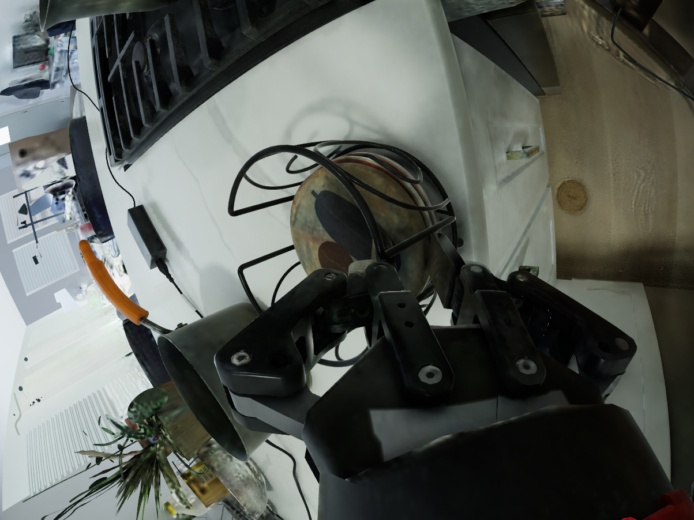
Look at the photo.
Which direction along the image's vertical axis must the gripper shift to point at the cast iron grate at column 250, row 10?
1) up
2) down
1)
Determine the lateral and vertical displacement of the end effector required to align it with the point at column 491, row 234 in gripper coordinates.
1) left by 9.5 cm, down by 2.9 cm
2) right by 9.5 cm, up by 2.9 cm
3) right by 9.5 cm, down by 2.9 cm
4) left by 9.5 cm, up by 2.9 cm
3)
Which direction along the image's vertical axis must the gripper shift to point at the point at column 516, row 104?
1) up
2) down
1)
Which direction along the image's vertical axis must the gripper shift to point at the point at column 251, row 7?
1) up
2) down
1)
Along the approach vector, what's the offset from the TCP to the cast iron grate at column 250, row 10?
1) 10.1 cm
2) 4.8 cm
1)
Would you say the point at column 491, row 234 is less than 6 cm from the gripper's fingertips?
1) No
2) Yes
1)
